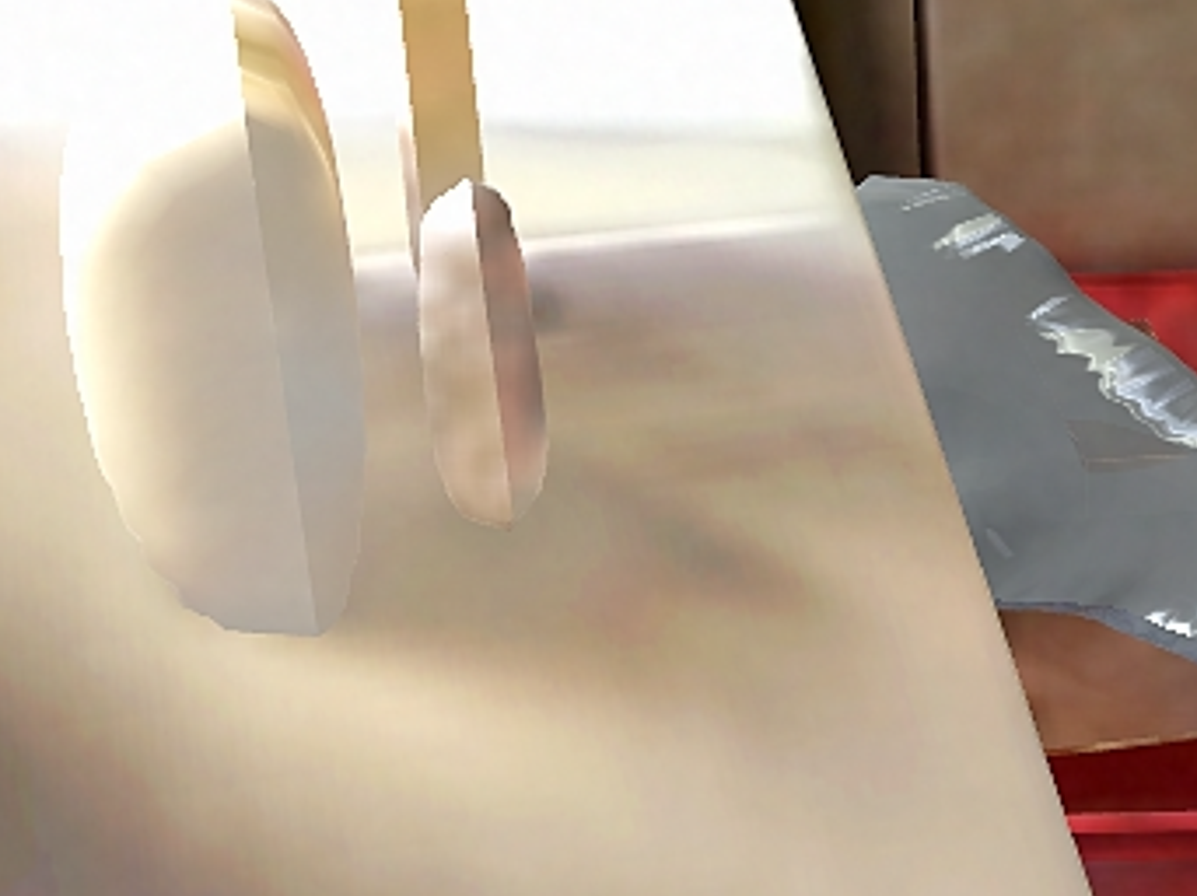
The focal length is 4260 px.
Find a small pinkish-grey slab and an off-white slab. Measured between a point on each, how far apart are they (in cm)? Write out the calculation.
Small pinkish-grey slab: pixel (481, 467), depth: about 124.5 cm
Off-white slab: pixel (166, 337), depth: about 121.1 cm
Gap across the image: about 9.0 cm
Depth gap = 124.5 - 121.1 = 3.4 cm
Straight-line distance = sqrt(gap across the image^2 + depth gap^2) = sqrt(9.0^2 + 3.4^2) = 9.6 cm
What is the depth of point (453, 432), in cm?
124.6
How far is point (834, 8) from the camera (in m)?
2.461
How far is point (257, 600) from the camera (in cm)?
122.8
